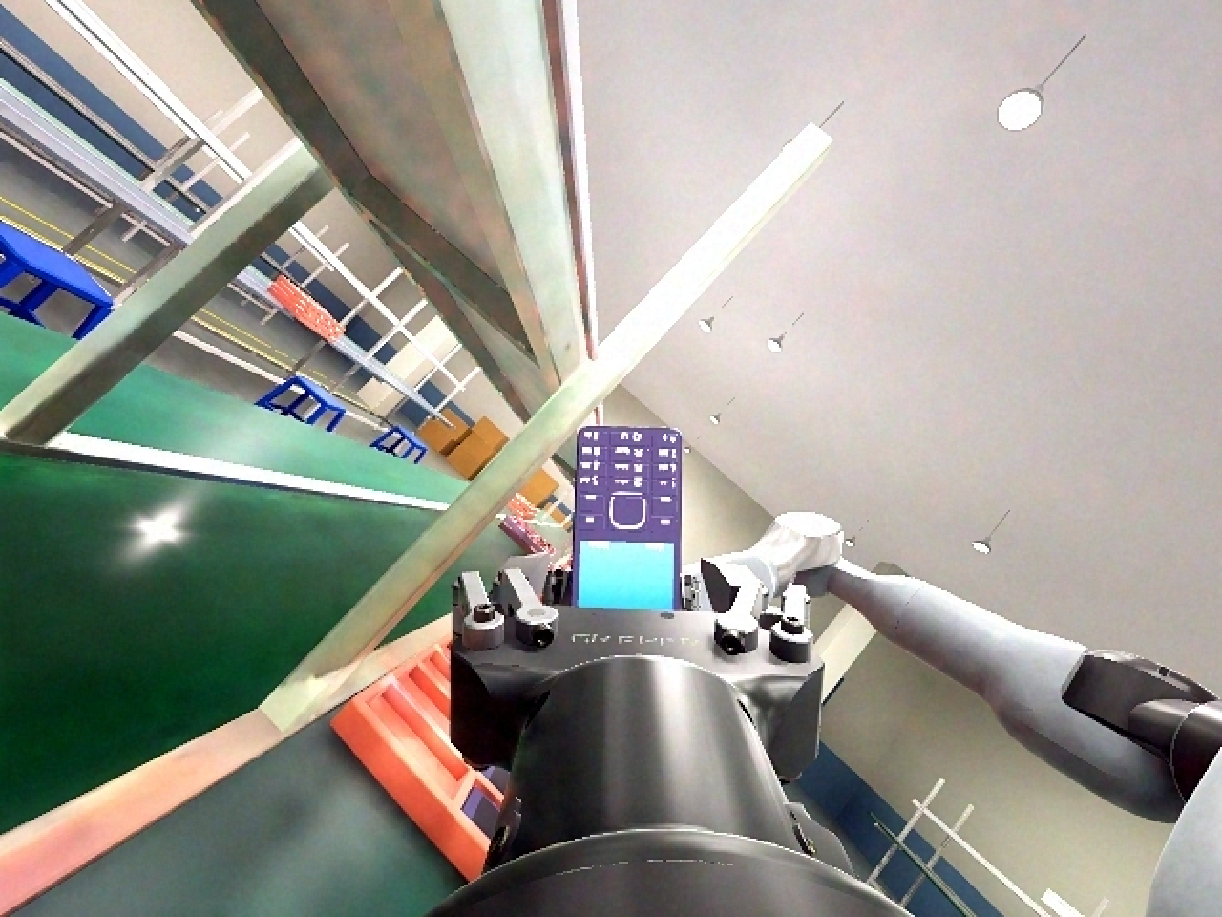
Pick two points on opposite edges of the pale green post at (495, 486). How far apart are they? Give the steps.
Physical size ~ 85.2 cm
Edges: (273, 723), (828, 135)
Size in the image = sqrt((828 - 273)**2 + (723 - 135)**2) = 809 px
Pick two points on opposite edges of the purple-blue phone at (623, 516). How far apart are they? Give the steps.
Physical size ~ 5.5 cm
Edges: (572, 515), (681, 519)
Size in the image = sqrt((681 - 572)**2 + (519 - 515)**2) = 109 px
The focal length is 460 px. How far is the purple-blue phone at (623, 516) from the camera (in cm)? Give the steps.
Distance from the camera = focal length * physical size / size in the image = 460 * 5.5 / 109 = 23.2 cm
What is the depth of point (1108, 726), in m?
0.409
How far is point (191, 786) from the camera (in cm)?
33.7
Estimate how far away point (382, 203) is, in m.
0.522
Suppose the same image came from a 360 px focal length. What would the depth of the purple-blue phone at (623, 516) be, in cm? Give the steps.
Distance from the camera = focal length * physical size / size in the image = 360 * 5.5 / 109 = 18.2 cm
